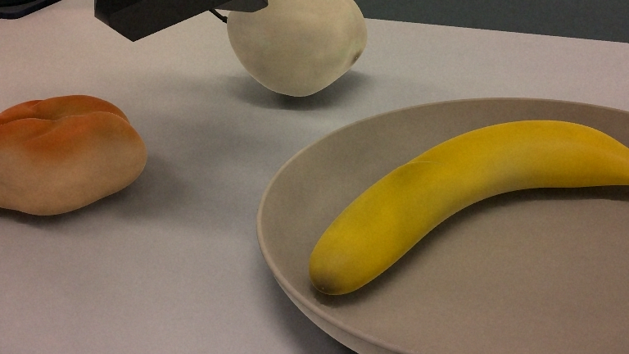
### What depth does the camera see the orange brown bread roll at pixel (70, 152) at? Tell me briefly.
Around 44 cm.

### Estimate the distance from the camera to the yellow banana at pixel (424, 199). Tell me briefly.
Looks like 38 cm.

### From pixel (100, 245), how far is the orange brown bread roll at pixel (70, 152)? Tell me briefly.
It comes to 5 cm.

### What's the range from the camera to pixel (312, 285)? Tell me briefly.
Its depth is about 37 cm.

### How far into the scene is pixel (456, 74), counting from the camera? Tell me briefly.
Estimated at 59 cm.

